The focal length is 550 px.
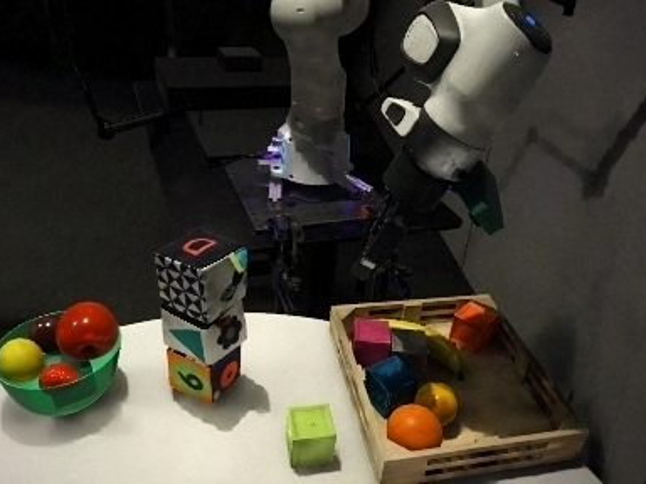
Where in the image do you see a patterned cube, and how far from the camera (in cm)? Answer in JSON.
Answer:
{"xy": [190, 336], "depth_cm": 71.1}

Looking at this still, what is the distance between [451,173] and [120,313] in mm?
1734

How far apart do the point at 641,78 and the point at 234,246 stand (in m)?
1.16

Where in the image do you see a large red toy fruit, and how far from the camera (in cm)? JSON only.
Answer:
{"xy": [83, 328], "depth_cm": 71.3}

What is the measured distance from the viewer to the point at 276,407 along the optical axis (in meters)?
0.78

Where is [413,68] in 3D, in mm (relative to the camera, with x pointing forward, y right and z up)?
(625, 102, 198)

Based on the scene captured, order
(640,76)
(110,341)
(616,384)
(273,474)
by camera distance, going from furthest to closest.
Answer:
(616,384) > (640,76) > (110,341) > (273,474)

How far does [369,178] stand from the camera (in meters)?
1.34

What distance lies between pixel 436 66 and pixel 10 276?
2125 mm

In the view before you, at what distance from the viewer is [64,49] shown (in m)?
0.76

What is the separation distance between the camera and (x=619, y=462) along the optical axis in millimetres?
1399

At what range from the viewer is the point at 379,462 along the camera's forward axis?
2.184 feet

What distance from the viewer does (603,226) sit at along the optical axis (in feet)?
4.81

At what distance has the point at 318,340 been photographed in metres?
0.90

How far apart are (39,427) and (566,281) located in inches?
56.43

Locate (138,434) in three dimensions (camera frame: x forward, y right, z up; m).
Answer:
(0.726, -0.238, -0.249)

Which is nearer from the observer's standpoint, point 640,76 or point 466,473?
point 466,473

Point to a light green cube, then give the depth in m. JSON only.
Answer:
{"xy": [312, 426], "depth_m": 0.692}

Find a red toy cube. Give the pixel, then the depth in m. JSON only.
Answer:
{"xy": [476, 321], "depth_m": 0.881}

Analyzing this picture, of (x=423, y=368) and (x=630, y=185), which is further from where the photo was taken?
(x=630, y=185)

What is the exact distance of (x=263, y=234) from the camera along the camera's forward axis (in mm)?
1076
